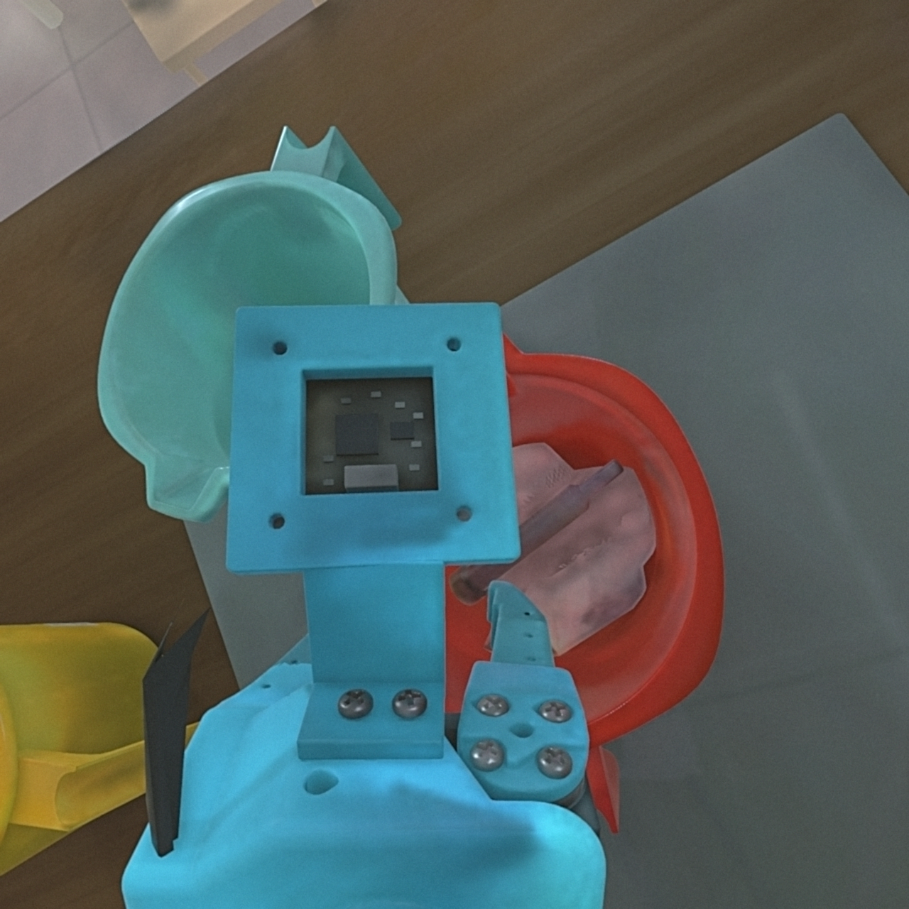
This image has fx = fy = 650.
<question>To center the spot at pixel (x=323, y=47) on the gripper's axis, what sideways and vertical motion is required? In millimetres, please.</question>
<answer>The offset is 78 millimeters to the left and 193 millimeters up.</answer>
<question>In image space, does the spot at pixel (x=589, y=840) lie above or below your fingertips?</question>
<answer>The spot at pixel (x=589, y=840) appears below the fingertips in the 2D image.</answer>
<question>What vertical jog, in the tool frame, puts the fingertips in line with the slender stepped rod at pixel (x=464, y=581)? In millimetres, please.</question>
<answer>In the gripper's own frame, the vertical correction needed to align with the slender stepped rod at pixel (x=464, y=581) is 42 millimeters down.</answer>
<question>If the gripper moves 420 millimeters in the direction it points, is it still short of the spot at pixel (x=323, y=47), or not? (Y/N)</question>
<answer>N</answer>
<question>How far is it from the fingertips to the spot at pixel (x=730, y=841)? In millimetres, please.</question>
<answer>Estimated at 195 millimeters.</answer>
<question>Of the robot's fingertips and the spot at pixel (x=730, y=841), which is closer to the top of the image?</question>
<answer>The robot's fingertips are nearer the top of the image than the spot at pixel (x=730, y=841).</answer>
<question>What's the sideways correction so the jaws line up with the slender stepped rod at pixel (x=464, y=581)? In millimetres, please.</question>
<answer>I'd say 6 millimeters to the right.</answer>
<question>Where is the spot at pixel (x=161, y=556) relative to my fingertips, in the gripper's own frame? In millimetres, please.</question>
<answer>In gripper coordinates, the offset from the fingertips to the spot at pixel (x=161, y=556) is 168 millimeters to the left, 88 millimeters down and 174 millimeters forward.</answer>
